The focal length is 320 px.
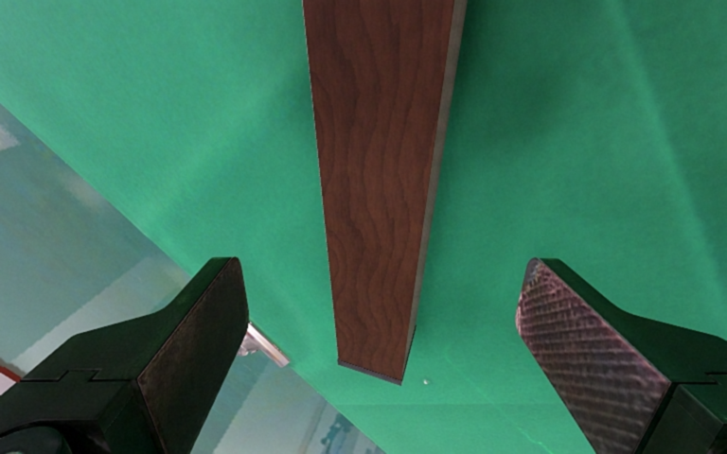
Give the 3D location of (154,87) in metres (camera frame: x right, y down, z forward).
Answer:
(-0.118, -0.079, 0.178)

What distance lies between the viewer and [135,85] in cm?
18.2

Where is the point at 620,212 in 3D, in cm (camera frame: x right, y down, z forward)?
(11.0, -0.6, 13.5)

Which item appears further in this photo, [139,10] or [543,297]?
[139,10]

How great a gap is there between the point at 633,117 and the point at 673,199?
0.04 meters

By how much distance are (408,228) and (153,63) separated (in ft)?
0.54

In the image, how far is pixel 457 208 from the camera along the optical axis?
0.524ft

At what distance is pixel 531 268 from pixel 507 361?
0.569 ft

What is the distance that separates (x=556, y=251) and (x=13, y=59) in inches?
13.56

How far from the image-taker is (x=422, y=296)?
0.677ft

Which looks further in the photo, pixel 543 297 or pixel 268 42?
pixel 268 42

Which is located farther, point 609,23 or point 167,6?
point 167,6

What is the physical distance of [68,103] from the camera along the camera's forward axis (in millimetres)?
210

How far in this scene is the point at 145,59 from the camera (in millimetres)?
169

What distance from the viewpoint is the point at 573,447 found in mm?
252

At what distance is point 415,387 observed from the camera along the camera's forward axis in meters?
0.28

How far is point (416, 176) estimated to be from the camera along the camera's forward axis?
0.357 feet
